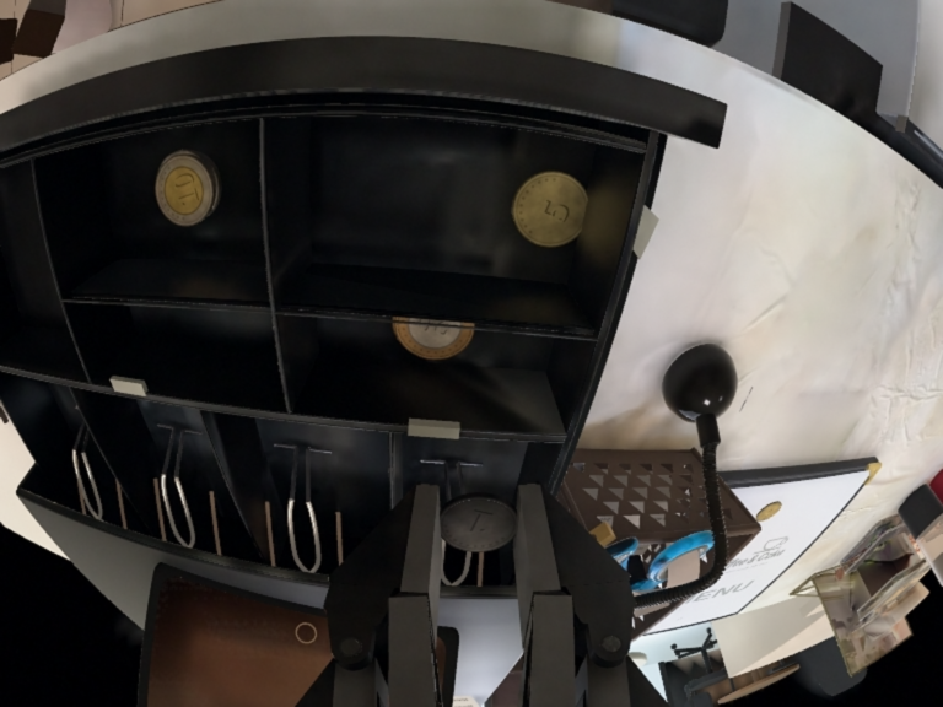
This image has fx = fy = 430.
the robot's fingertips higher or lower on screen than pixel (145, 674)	higher
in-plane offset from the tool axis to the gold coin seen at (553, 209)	right 2.5 cm; up 8.2 cm
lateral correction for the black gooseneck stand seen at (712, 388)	right
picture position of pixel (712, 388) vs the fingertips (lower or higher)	higher
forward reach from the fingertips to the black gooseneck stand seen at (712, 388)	8.3 cm
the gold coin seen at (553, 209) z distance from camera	13.6 cm
